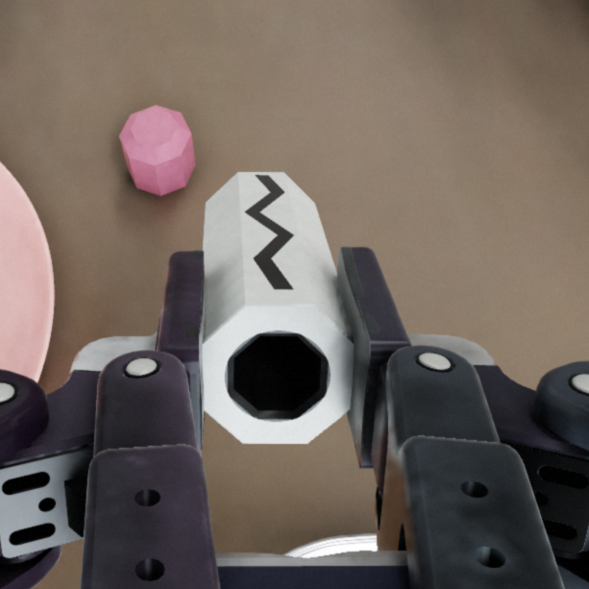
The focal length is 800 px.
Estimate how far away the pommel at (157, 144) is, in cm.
34.4
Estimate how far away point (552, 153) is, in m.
0.354
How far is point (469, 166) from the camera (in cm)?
35.3
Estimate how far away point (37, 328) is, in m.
0.300
